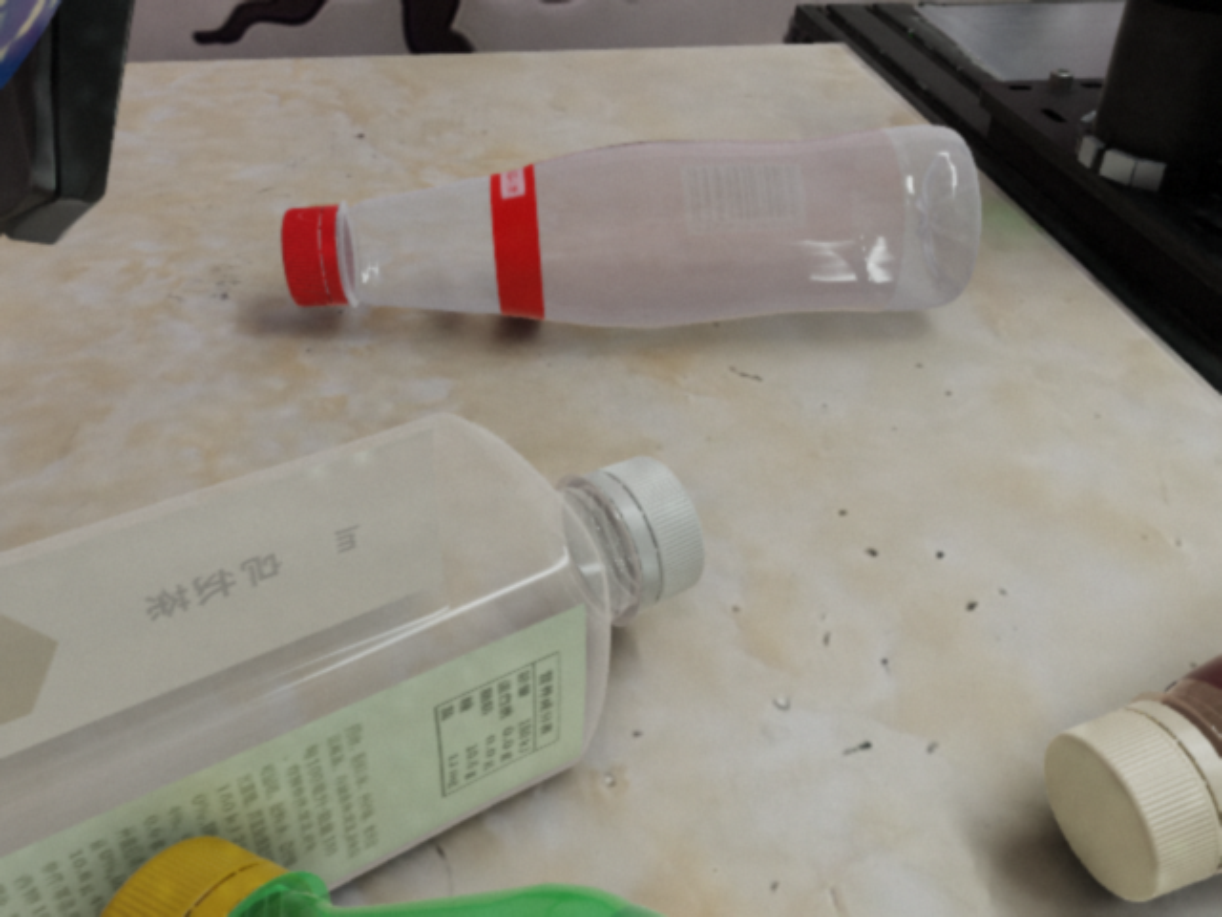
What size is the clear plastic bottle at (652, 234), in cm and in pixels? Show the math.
Real size ≈ 18.9 cm
Endpoints: (320, 255), (981, 214)
Size in pixels = √((981 - 320)² + (255 - 214)²) = 662 px
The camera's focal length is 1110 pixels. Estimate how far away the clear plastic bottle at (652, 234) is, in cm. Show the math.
Depth = focal length · real size / size in pixels = 1110 · 18.9 / 662 = 31.7 cm
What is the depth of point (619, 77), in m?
0.56
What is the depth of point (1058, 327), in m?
0.35
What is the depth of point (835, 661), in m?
0.23
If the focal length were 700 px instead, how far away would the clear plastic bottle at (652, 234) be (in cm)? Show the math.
Depth = focal length · real size / size in pixels = 700 · 18.9 / 662 = 20.0 cm
